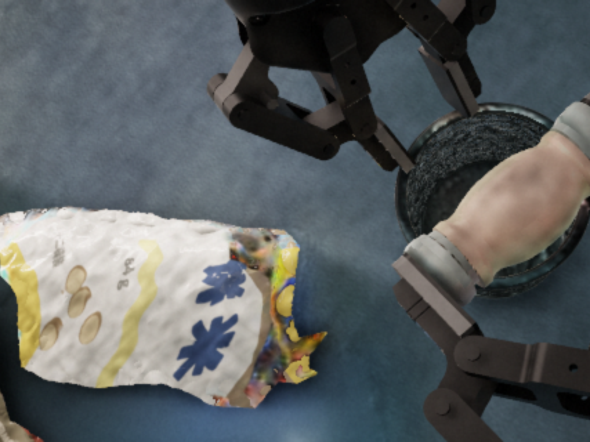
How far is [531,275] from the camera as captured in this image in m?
0.353

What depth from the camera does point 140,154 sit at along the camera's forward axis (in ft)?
1.718

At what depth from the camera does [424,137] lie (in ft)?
1.235

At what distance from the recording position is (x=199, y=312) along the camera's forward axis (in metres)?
0.452

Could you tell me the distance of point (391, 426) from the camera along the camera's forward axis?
17.83 inches

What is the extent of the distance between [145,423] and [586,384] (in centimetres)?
33.2

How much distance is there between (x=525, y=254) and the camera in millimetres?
266

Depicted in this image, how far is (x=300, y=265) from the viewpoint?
1.584ft

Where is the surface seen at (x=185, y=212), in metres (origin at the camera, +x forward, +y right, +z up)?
(0.508, -0.071, 0.006)

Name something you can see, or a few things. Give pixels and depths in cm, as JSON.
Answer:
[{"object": "beige toy", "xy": [459, 254], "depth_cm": 26.3}]

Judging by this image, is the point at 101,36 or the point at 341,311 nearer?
the point at 341,311

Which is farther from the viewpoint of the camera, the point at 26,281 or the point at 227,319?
the point at 26,281

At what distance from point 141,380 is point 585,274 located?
0.886ft

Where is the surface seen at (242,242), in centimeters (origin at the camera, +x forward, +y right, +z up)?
(45.3, -3.0, -1.2)

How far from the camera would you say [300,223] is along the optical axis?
0.488 m

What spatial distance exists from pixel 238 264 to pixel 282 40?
0.581ft

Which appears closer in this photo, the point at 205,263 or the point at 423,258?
the point at 423,258

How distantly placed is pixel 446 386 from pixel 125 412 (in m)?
0.301
